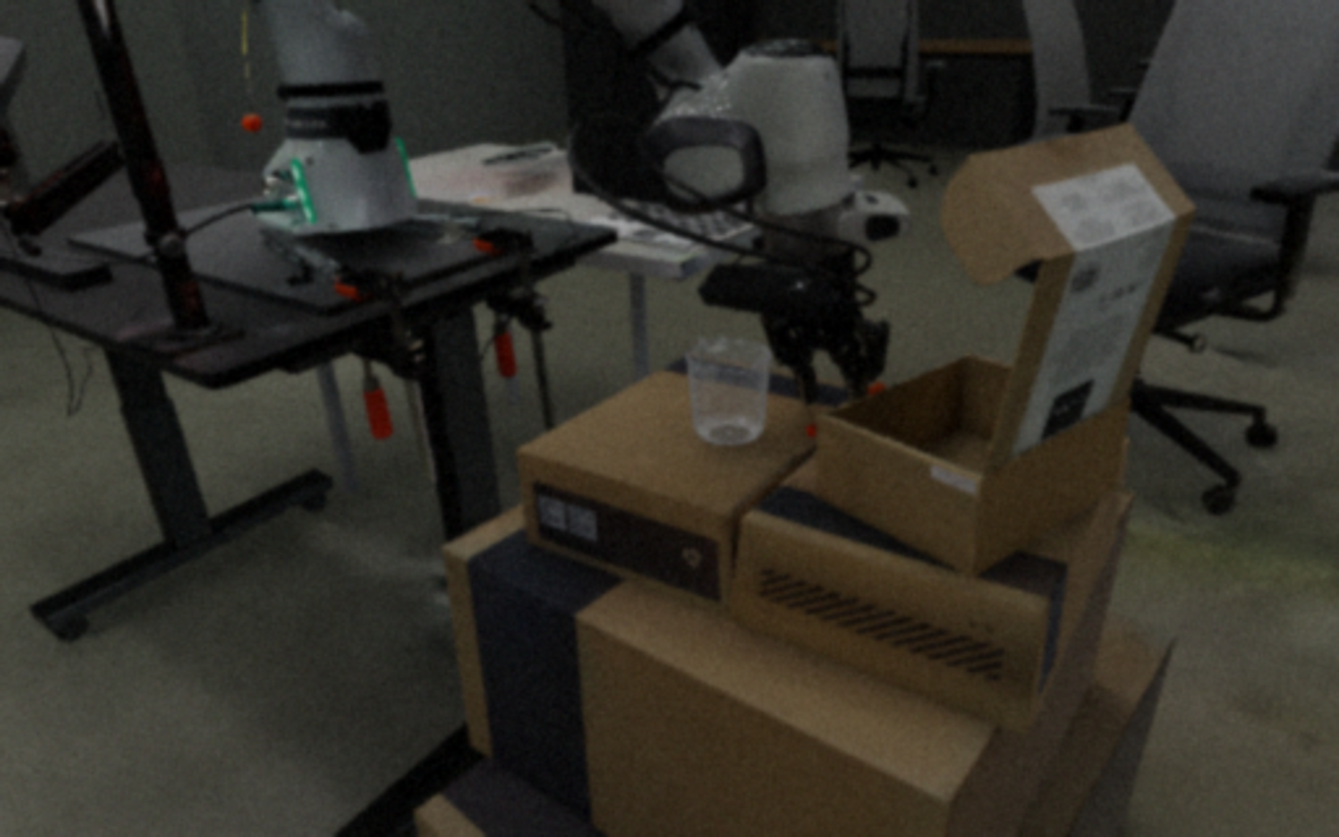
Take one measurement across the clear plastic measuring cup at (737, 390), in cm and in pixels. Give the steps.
Real size: about 7.1 cm
Edge pixels: (690, 387), (765, 393)
Size in the image = sqrt((765 - 690)^2 + (393 - 387)^2) = 75 px
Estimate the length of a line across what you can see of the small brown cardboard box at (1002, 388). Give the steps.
Real size: about 33.5 cm
Edge pixels: (913, 546), (1142, 141)
Size in the image = sqrt((1142 - 913)^2 + (546 - 141)^2) = 465 px
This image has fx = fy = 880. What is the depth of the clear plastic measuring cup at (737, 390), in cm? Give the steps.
Distance from the camera = focal length * real size / size in the image = 880 * 7.1 / 75 = 83.3 cm
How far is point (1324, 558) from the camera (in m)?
1.830
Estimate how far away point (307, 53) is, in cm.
98.1
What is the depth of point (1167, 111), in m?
2.139
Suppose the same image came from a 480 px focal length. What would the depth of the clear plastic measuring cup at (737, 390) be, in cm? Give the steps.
Distance from the camera = focal length * real size / size in the image = 480 * 7.1 / 75 = 45.4 cm
